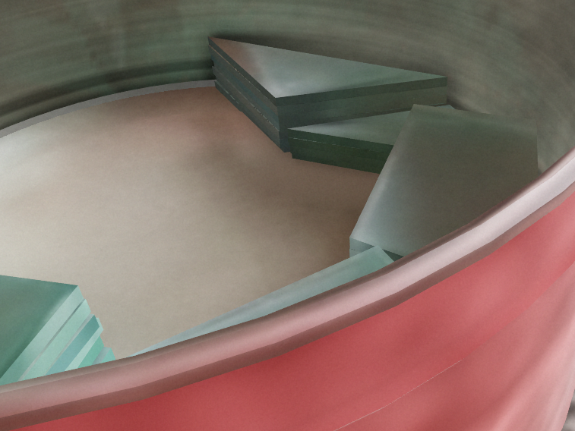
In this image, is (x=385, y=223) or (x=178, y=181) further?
(x=178, y=181)

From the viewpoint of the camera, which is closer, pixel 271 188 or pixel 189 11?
pixel 271 188

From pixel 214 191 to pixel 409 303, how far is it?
0.498 ft

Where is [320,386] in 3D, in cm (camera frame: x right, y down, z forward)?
(0.3, 1.5, 5.2)

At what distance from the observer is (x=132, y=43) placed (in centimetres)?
25.1

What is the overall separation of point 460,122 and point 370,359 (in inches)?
4.95

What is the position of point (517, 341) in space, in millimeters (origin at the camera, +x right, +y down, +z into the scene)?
(26, 14, 70)

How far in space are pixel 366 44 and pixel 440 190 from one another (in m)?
0.104

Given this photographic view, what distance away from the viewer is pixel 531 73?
6.81 inches

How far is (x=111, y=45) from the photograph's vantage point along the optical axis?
0.249 metres

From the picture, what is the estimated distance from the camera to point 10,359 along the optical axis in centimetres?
8.9

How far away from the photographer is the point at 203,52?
0.256 meters

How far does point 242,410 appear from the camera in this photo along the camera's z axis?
0.050 m

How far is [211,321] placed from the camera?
0.369 ft

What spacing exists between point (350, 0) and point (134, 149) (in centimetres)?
9.4

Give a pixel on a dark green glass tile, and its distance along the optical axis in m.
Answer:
(374,162), 0.197 m

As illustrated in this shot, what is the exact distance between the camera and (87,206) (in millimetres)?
199

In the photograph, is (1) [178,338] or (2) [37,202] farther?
(2) [37,202]
